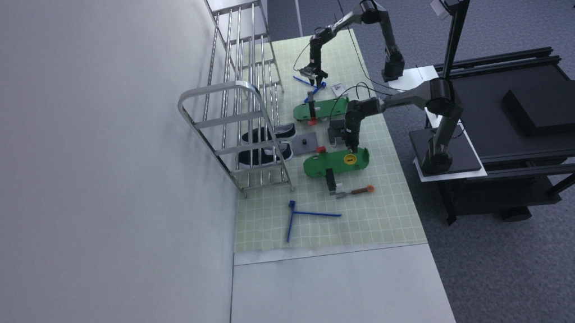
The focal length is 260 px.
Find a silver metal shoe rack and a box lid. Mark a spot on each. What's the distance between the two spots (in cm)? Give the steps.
Silver metal shoe rack: at (225, 86), depth ≈ 64.3 cm
Box lid: at (305, 144), depth ≈ 125.0 cm
Gap in the image plane ≈ 26.6 cm
Depth gap = 125.0 - 64.3 = 60.7 cm
Total distance = √(gap in the image plane² + depth gap²) = √(26.6² + 60.7²) = 66.3 cm
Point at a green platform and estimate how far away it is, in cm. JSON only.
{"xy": [299, 111], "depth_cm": 132.4}
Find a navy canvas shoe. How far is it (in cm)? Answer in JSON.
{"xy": [282, 135], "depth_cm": 116.5}
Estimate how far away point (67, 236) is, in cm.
39.9
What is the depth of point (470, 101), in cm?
127.1
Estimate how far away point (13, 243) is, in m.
0.330
